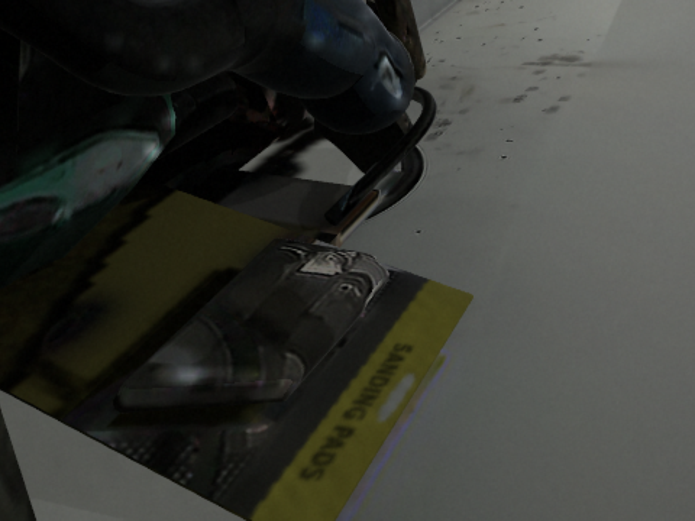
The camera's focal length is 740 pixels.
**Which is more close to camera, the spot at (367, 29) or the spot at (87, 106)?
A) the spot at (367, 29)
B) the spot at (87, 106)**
B

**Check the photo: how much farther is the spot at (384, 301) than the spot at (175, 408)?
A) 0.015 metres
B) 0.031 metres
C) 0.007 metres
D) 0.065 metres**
D

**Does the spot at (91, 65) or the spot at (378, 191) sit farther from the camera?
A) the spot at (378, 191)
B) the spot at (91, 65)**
A

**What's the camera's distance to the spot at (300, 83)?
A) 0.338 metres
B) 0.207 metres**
A

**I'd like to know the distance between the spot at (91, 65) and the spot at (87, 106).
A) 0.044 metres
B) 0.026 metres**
A

